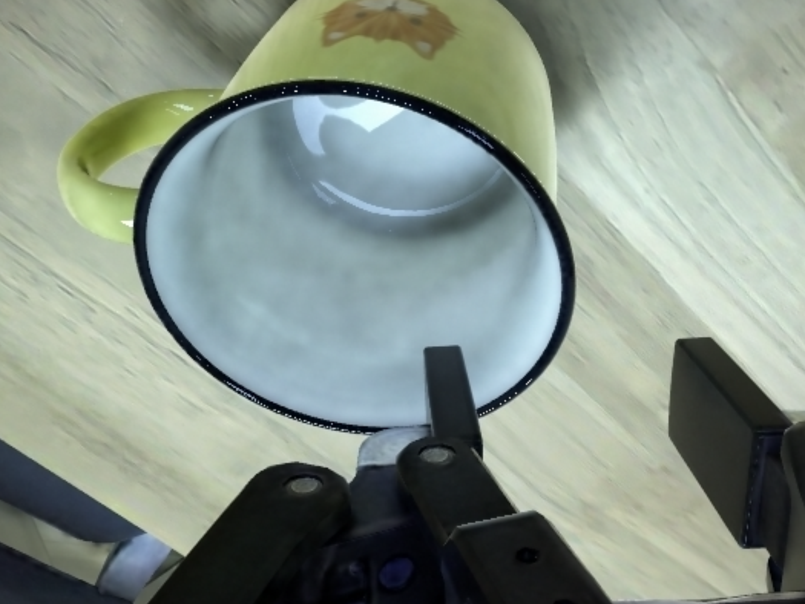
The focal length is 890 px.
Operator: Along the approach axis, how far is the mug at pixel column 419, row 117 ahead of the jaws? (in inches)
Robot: 3.7 in
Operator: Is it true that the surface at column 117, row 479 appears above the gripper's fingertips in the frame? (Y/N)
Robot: N
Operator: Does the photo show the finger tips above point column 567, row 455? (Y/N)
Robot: Y
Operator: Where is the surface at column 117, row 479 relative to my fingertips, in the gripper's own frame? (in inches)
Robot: left: 6.0 in, then down: 5.5 in, then forward: 7.6 in
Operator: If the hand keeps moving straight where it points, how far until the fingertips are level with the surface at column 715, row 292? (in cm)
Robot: 11.1 cm
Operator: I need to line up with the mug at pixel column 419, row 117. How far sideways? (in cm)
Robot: left: 2.4 cm
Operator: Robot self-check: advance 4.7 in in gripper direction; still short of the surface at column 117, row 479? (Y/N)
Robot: Y
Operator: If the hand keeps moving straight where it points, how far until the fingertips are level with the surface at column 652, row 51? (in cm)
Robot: 8.9 cm
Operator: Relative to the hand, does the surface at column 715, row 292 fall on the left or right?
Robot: right
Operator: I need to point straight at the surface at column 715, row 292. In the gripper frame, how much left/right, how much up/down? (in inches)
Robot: right: 2.8 in, then down: 0.9 in
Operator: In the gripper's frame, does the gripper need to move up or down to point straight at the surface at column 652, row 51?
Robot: up
